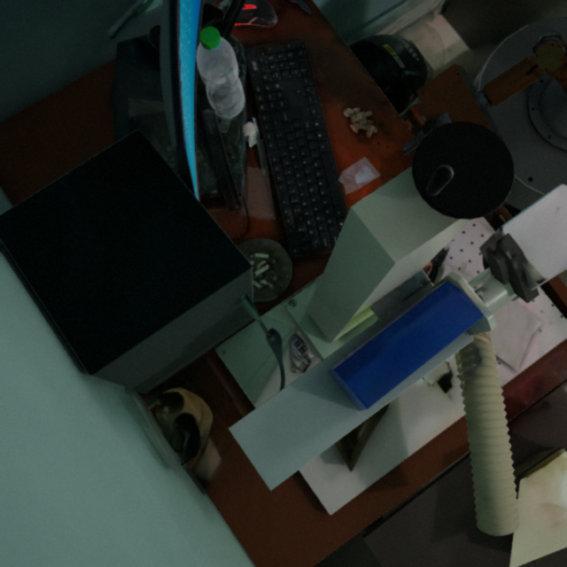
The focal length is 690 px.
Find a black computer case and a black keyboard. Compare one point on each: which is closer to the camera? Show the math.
Black computer case: at (140, 280), depth ~ 86.5 cm
Black keyboard: at (300, 127), depth ~ 134.6 cm
Compare the depths: 86.5 < 134.6
Closer: black computer case
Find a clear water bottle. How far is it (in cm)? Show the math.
Location: (224, 59)
Opposite edges: (203, 82), (238, 74)
Size in the image = sqrt((238 - 203)**2 + (82 - 74)**2) = 36 px
Actual size ~ 6.0 cm
Depth = focal length * actual size / size in the image = 690 * 6.0 / 36 = 115.0 cm
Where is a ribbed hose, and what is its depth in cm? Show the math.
Location: (490, 451)
Opposite edges: (468, 437), (507, 432)
Size in the image = sqrt((507 - 468)**2 + (437 - 432)**2) = 39 px
Actual size ~ 5.9 cm
Depth = focal length * actual size / size in the image = 690 * 5.9 / 39 = 104.4 cm
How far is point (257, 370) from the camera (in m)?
1.247
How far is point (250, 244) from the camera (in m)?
1.302
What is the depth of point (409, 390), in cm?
124.9
